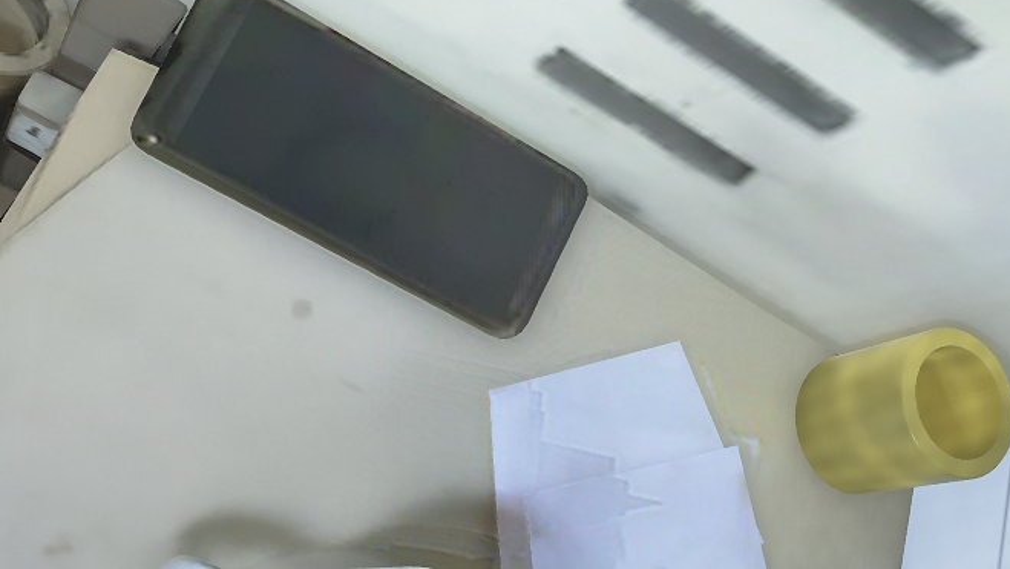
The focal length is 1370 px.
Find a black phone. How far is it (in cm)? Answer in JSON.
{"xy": [488, 223], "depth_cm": 56.2}
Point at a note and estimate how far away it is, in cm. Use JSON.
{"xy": [544, 425], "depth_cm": 55.9}
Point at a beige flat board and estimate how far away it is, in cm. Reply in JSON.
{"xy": [72, 163], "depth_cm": 50.2}
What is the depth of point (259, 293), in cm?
51.9
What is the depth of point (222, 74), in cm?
52.5
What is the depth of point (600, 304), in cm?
59.0
